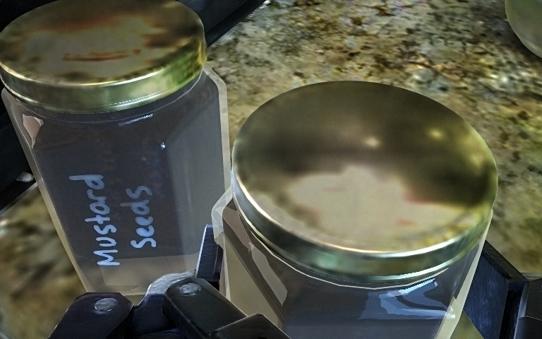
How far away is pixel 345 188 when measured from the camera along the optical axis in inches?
4.45

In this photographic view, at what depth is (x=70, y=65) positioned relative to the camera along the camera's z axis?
0.146 metres

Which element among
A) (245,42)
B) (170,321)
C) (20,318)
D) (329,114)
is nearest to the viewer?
(170,321)

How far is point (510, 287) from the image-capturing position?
4.97 inches

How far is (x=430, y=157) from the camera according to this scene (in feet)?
0.398

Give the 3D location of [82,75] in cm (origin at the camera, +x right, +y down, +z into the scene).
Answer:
(-5.4, -2.7, 14.2)

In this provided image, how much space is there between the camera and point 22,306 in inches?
7.87

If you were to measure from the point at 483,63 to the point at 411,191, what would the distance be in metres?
0.279

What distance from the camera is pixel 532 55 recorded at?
1.188 feet

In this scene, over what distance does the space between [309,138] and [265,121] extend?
0.014 meters

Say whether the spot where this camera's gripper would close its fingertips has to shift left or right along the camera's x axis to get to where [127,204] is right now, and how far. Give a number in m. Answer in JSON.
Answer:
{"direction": "left", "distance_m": 0.071}

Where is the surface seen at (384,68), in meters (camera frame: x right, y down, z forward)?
(0.079, -0.070, 0.341)

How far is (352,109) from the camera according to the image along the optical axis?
136 mm

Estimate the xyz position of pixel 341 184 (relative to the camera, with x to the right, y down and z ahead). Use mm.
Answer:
(16, 4, 114)

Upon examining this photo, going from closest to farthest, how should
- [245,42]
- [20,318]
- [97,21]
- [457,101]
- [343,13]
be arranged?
[97,21] < [20,318] < [457,101] < [245,42] < [343,13]

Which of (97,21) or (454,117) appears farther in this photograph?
(97,21)

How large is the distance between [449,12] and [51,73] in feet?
1.171

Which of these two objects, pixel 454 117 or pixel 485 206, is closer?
pixel 485 206

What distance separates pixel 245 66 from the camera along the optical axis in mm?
337

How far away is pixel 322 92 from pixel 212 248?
0.055 m

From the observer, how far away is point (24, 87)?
142 mm

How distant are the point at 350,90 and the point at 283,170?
0.131 feet

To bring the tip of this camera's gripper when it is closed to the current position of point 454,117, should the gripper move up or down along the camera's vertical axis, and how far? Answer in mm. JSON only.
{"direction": "up", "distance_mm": 39}

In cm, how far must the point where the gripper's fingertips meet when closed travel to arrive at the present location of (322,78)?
18.1

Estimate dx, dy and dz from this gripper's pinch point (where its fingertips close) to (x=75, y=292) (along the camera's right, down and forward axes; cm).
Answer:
(-10.4, 2.6, 3.4)

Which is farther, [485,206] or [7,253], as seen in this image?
[7,253]

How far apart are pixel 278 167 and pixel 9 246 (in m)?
0.161
